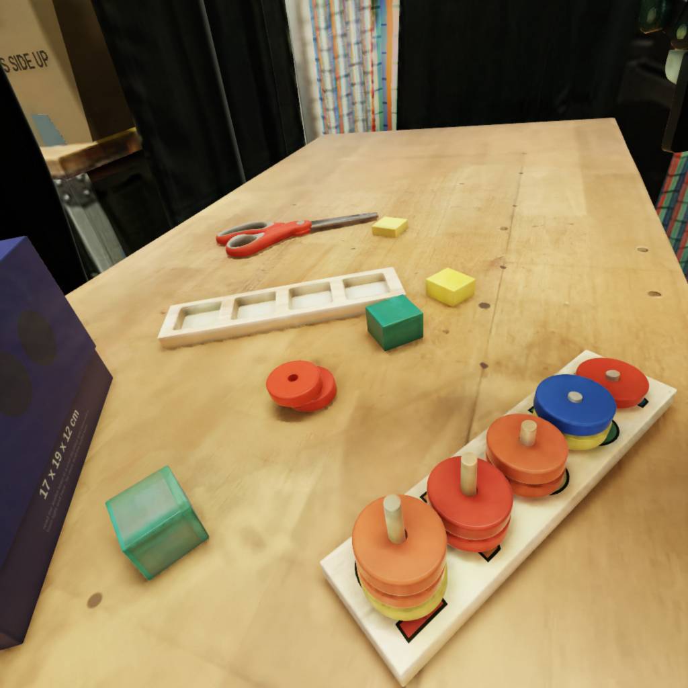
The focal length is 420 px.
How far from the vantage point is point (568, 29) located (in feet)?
2.622

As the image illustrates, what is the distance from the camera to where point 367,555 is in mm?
158

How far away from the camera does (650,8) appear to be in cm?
17.4

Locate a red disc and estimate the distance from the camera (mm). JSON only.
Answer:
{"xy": [297, 376], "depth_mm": 281}

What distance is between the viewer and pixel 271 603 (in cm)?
19.0

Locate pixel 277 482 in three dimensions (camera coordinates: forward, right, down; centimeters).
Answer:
(24.0, -3.8, 7.9)

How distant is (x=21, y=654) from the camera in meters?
0.186

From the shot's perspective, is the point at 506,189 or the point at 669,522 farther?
the point at 506,189

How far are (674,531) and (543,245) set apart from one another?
0.300m

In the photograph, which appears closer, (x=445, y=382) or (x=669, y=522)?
(x=669, y=522)

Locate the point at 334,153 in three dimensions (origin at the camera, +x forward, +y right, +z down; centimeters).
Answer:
(83.5, -1.8, -37.7)

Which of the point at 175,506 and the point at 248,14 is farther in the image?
the point at 248,14

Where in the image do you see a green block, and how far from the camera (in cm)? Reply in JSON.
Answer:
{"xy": [405, 326], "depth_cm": 31.4}

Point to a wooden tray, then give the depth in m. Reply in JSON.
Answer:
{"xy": [254, 317], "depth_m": 0.359}

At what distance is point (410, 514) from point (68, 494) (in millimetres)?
204

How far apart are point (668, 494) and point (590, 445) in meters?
0.041

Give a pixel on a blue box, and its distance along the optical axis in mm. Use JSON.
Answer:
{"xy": [97, 379], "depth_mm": 313}

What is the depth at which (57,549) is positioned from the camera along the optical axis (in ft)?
0.738

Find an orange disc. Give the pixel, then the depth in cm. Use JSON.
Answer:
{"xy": [410, 562], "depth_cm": 15.4}

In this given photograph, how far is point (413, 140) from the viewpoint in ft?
2.756

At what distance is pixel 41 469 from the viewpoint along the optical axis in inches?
8.94

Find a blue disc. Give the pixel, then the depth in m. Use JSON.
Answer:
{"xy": [596, 406], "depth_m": 0.213}

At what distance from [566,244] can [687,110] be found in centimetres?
25.9
